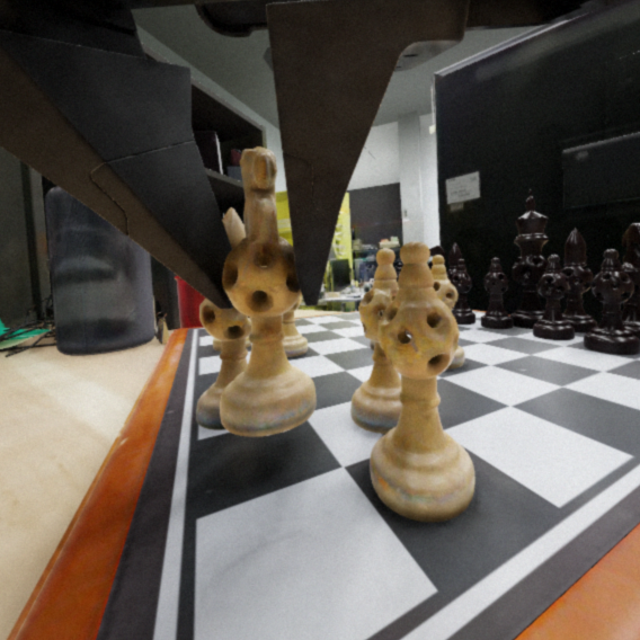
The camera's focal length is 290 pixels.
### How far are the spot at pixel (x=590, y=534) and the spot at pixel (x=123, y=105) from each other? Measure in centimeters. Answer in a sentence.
The segment joining the spot at pixel (x=590, y=534) and the spot at pixel (x=123, y=105) has a length of 13.9 centimeters.

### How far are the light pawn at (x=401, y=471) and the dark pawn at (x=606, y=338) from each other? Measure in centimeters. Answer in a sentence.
The segment joining the light pawn at (x=401, y=471) and the dark pawn at (x=606, y=338) has a length of 19.7 centimeters.

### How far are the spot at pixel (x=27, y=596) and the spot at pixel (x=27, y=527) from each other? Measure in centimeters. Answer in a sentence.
The segment joining the spot at pixel (x=27, y=596) and the spot at pixel (x=27, y=527) has a length of 3.1 centimeters.

